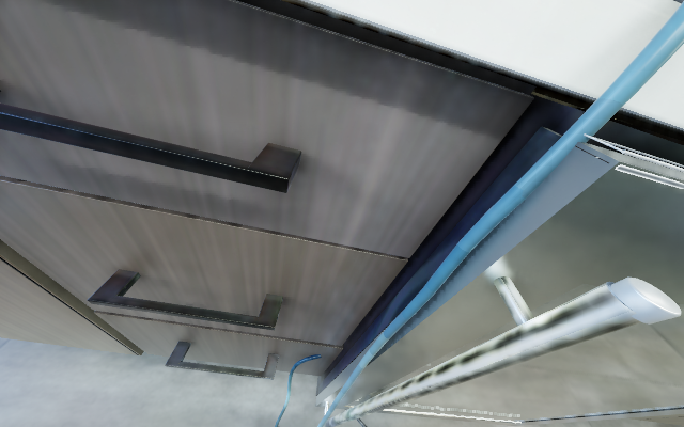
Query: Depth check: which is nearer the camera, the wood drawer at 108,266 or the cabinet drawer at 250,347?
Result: wood drawer
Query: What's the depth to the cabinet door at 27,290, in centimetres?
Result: 30.5
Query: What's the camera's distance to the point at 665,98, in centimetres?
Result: 9.9
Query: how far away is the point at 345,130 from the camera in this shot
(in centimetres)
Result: 13.4
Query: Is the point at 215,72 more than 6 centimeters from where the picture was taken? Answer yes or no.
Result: Yes
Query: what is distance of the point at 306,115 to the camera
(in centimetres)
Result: 12.9
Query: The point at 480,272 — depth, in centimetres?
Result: 12.3
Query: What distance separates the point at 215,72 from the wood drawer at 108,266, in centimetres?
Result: 30.4
